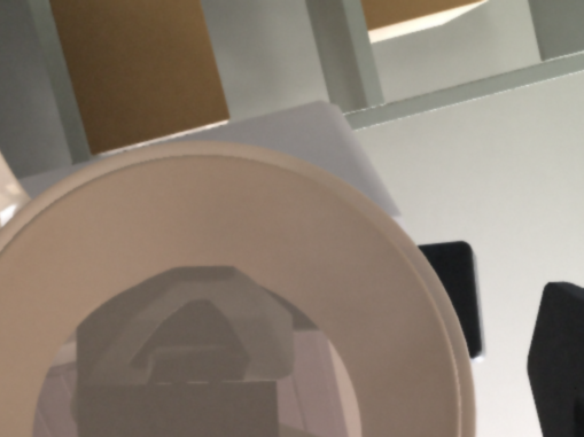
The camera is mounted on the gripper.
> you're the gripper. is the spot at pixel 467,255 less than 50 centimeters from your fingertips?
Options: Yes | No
Yes
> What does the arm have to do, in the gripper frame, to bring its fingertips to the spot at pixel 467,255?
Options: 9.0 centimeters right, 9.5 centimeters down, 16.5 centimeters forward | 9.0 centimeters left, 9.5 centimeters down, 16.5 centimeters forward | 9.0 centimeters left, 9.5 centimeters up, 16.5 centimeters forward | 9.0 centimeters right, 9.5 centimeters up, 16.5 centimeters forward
9.0 centimeters right, 9.5 centimeters down, 16.5 centimeters forward
